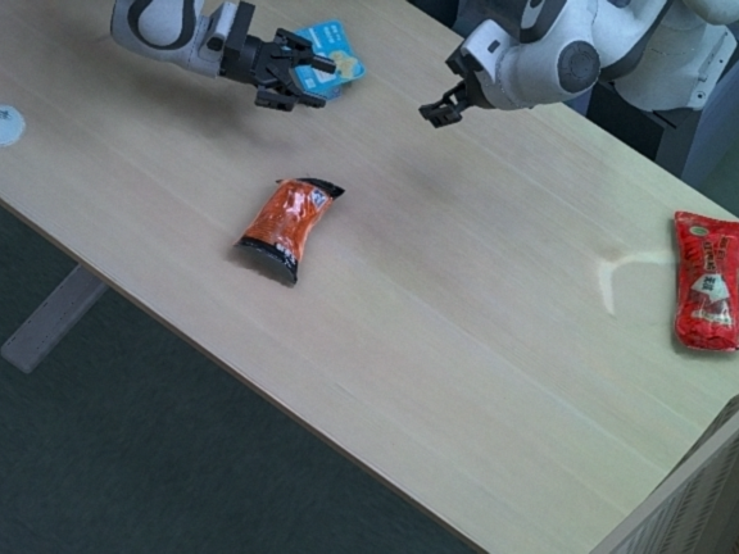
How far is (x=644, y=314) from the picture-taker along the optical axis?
3.473 m

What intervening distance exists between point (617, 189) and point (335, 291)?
1.581 ft

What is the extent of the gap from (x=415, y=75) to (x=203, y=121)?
34.9 cm

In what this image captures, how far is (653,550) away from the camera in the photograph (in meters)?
2.635

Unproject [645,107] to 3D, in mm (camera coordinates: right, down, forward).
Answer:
(441, -271, 3643)

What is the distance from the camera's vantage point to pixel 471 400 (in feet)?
11.119

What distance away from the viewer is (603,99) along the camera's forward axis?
3.699 m

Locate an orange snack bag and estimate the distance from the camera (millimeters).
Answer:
[275,248], 3445 millimeters

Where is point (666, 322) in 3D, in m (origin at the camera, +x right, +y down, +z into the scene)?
(0.451, 0.069, 3.468)

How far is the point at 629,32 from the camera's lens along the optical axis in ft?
10.415

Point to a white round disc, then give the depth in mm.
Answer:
[7,123], 3578 mm

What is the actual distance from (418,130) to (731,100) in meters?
0.766

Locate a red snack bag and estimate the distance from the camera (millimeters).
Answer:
(707, 264), 3477 millimeters

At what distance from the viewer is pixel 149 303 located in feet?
11.290

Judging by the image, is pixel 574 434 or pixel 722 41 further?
pixel 722 41

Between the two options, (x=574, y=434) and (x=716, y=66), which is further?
(x=716, y=66)

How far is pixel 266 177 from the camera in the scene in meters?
3.557

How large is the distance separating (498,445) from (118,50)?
2.956ft

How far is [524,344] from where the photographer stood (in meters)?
3.438
